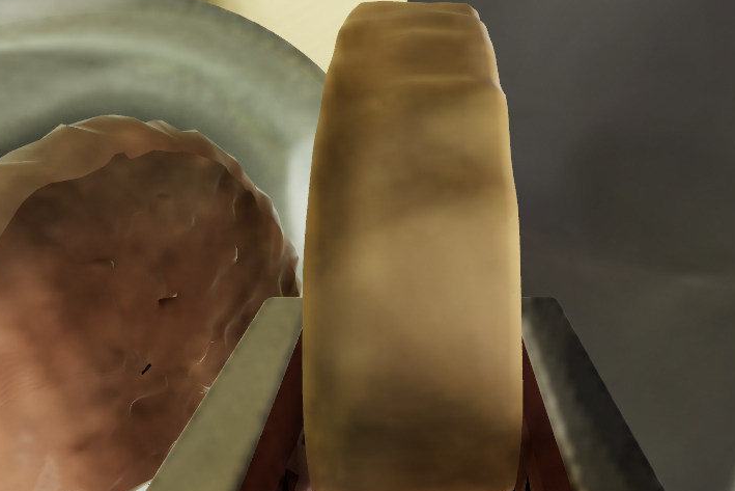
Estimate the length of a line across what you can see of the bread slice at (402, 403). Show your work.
True size ≈ 1.7 cm
Edge pixels: (302, 403), (522, 403)
Size in pixels = 522 − 302 = 220 px
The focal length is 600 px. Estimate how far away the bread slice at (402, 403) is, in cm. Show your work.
Distance = focal length × true size / size in pixels = 600 × 1.7 / 220 = 4.6 cm
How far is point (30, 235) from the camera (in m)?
0.09
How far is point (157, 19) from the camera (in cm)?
9.0
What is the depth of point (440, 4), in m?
0.08
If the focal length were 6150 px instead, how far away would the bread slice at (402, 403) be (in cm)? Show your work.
Distance = focal length × true size / size in pixels = 6150 × 1.7 / 220 = 47.5 cm
